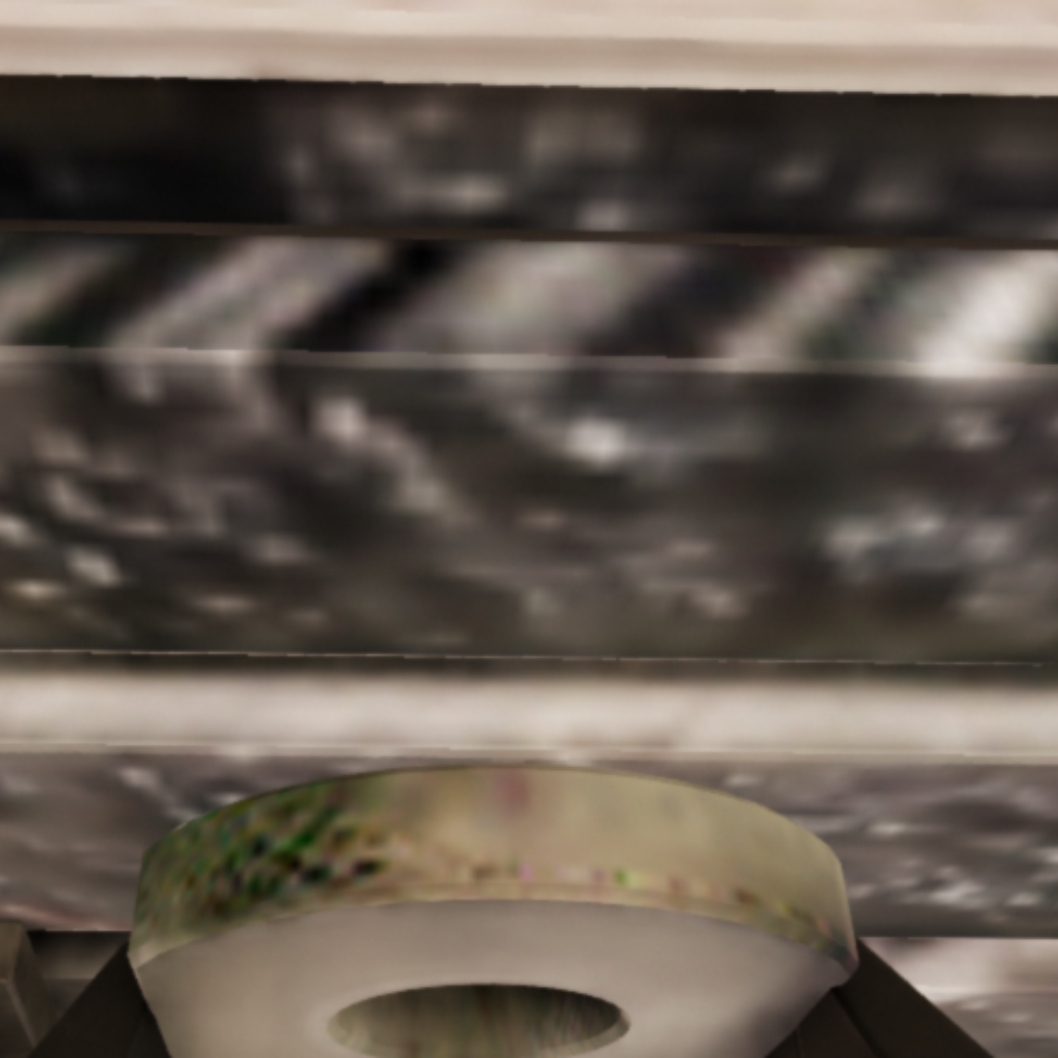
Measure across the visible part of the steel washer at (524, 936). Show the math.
True size ~ 3.8 cm
Endpoints: (131, 936), (853, 936)
Size in pixels = 853 - 131 = 722 px
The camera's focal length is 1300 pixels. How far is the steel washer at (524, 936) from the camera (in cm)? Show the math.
Depth = focal length * true size / size in pixels = 1300 * 3.8 / 722 = 6.8 cm
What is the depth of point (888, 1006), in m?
0.07
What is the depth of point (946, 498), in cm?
9.7
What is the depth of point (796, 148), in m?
0.09
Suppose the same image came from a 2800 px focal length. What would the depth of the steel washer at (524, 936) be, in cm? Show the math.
Depth = focal length * true size / size in pixels = 2800 * 3.8 / 722 = 14.7 cm
